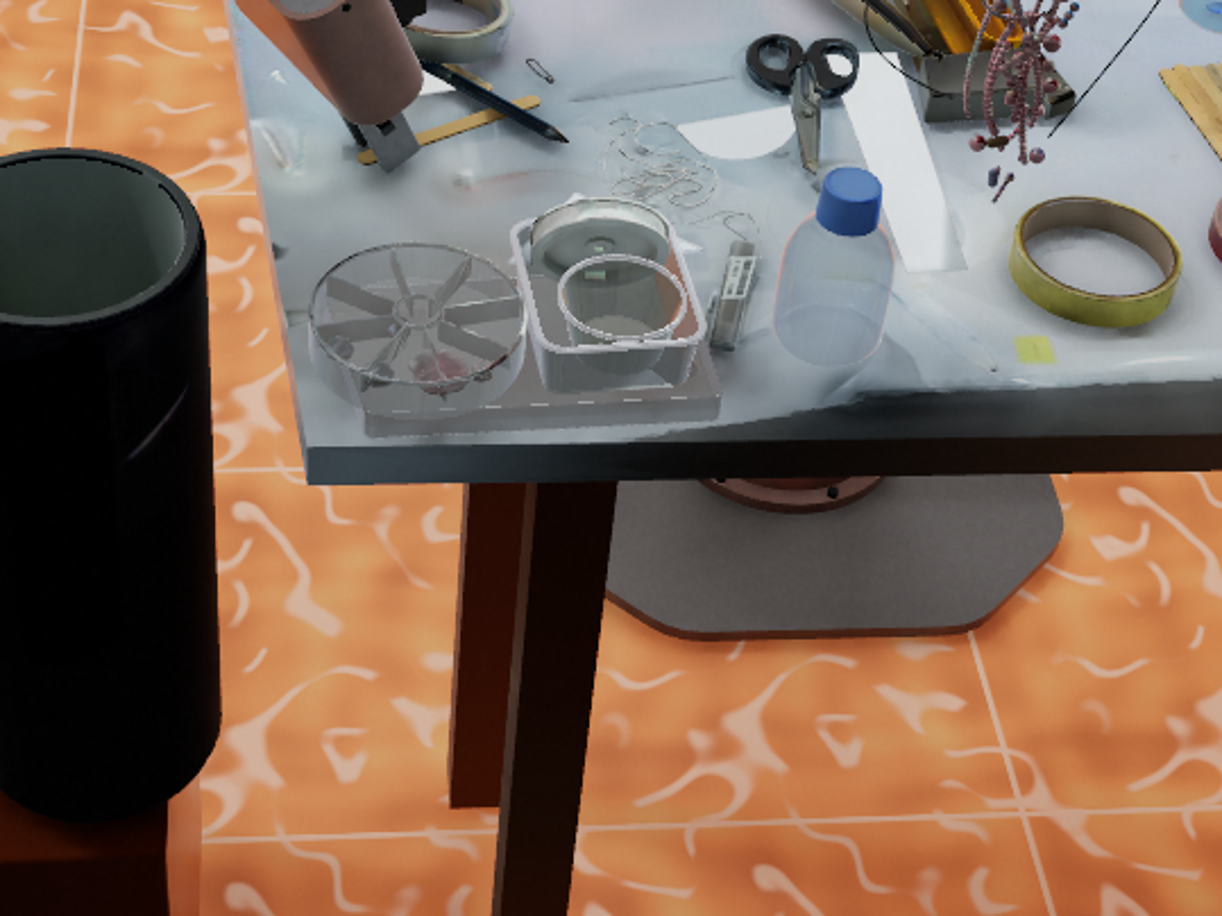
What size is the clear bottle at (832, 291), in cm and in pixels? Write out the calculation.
Actual size ≈ 5.3 cm
Opposite edges: (777, 280), (888, 303)
Apparent size = √((888 − 777)² + (303 − 280)²) = 113 px
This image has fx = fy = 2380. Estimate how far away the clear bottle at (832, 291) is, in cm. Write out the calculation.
Distance = focal length × actual size ÷ apparent size = 2380 × 5.3 ÷ 113 = 111.6 cm
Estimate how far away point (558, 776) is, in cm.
131.8
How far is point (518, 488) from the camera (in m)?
1.622
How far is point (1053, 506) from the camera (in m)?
2.118
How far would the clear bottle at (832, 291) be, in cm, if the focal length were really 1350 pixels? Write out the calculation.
Distance = focal length × actual size ÷ apparent size = 1350 × 5.3 ÷ 113 = 63.3 cm
